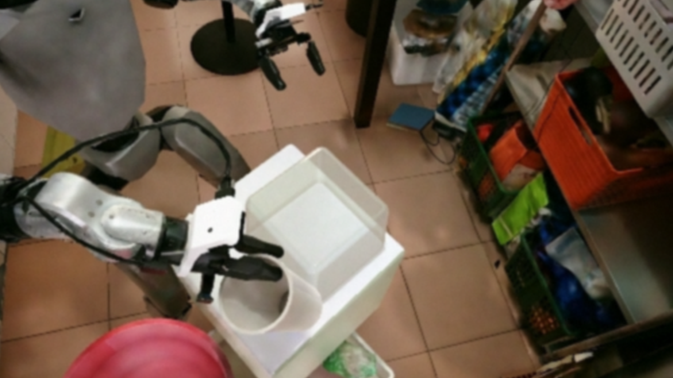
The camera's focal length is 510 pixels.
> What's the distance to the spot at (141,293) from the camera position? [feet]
5.1
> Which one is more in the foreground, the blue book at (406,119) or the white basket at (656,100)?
white basket
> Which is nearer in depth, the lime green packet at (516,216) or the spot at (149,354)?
spot at (149,354)
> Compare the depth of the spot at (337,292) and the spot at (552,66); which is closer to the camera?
spot at (337,292)
